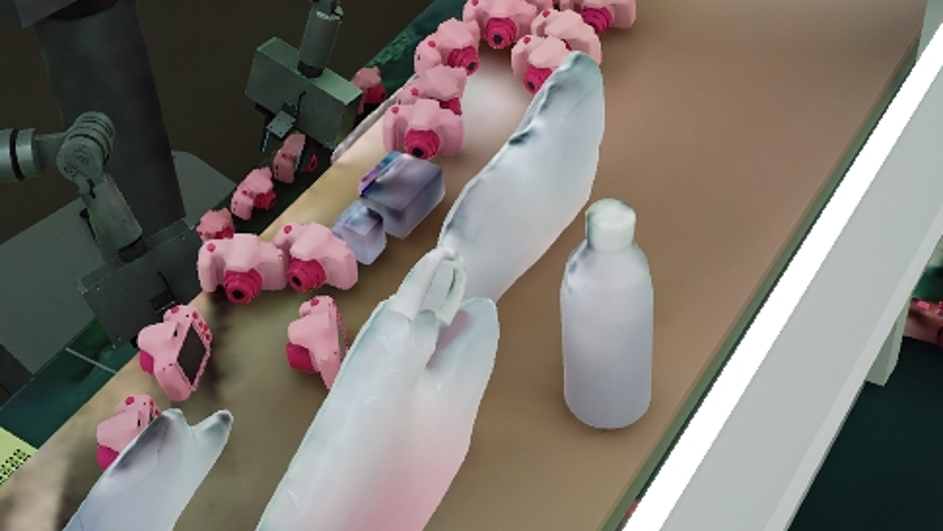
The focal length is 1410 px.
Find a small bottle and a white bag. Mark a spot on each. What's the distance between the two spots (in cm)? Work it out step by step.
Small bottle: pixel (621, 354), depth ~ 105.0 cm
White bag: pixel (411, 401), depth ~ 96.9 cm
Offset in the image plane ~ 16.4 cm
Depth offset = 105.0 - 96.9 = 8.1 cm
Straight-line distance = sqrt(offset in the image plane**2 + depth offset**2) = sqrt(16.4**2 + 8.1**2) = 18.3 cm
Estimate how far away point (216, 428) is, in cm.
99.1
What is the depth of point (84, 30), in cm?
203.6
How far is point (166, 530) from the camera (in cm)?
94.2
